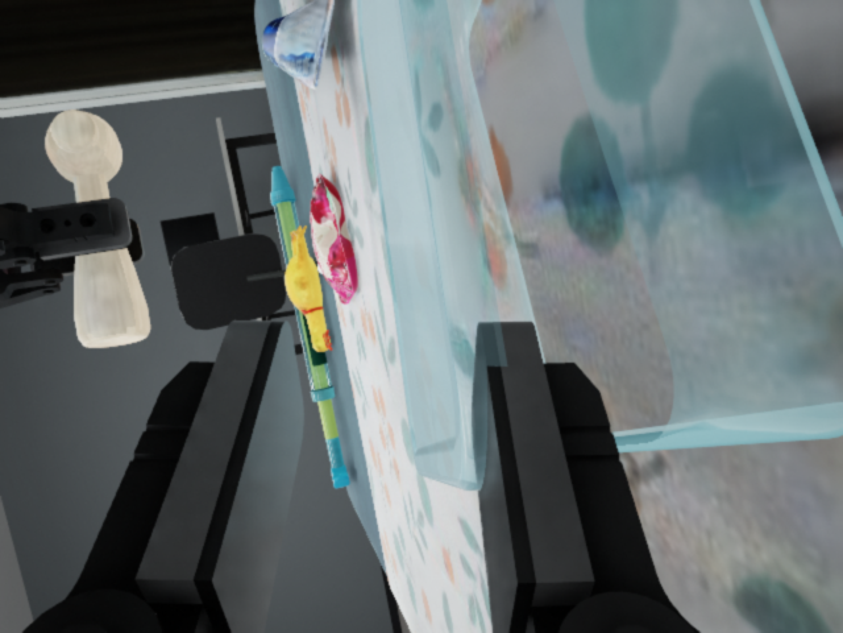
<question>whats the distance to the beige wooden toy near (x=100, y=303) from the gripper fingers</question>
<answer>I'd put it at 25.1 cm.</answer>
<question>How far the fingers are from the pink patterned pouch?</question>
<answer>That's about 44.2 cm.</answer>
